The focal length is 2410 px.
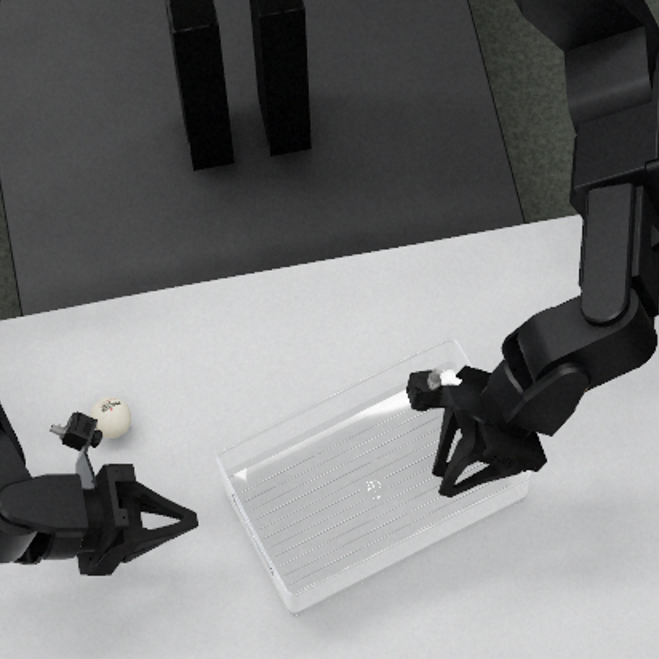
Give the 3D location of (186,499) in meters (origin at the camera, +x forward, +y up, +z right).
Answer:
(2.306, -0.163, -0.137)

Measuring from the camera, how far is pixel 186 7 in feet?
8.261

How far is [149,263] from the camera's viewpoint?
284.3 cm

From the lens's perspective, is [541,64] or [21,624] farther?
[541,64]

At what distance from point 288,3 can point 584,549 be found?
68.1 centimetres

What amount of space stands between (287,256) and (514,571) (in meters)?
0.688

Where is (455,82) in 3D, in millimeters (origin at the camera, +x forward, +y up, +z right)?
(2924, 301, 153)

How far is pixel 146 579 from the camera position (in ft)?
7.475

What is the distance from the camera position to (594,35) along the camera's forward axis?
222.1 cm

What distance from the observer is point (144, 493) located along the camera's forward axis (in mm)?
2191

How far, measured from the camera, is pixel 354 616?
2262 mm

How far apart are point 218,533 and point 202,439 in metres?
0.096

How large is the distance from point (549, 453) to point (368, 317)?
22.4 centimetres

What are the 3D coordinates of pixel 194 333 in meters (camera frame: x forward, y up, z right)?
(2.368, -0.004, -0.133)

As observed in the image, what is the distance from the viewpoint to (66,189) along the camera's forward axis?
287.9 centimetres

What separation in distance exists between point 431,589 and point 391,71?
2.841ft

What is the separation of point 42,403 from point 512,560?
0.479 m

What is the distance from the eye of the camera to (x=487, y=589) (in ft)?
7.446

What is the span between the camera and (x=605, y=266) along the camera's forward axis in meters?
2.089
